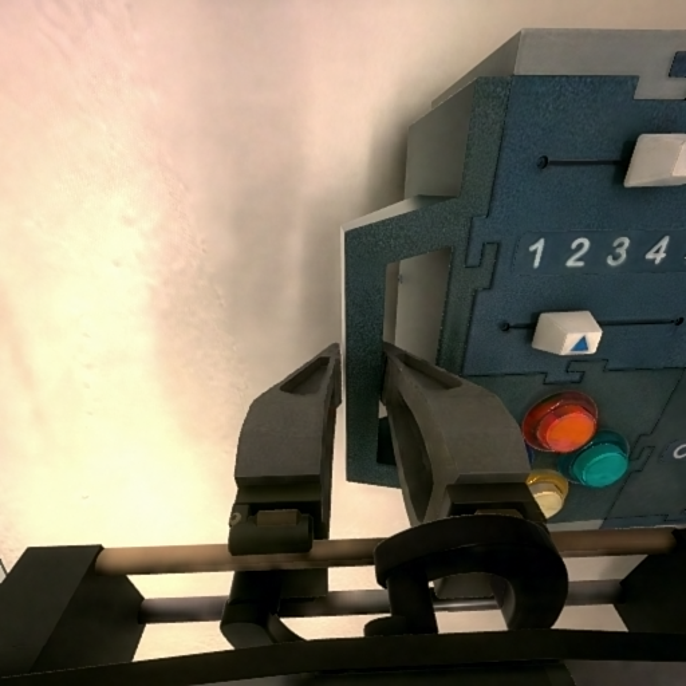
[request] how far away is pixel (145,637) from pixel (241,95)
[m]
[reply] about 0.513 m
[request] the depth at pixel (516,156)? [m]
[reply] about 0.100 m
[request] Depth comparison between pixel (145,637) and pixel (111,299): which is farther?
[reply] pixel (145,637)
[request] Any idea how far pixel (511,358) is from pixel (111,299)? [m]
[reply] about 0.221 m
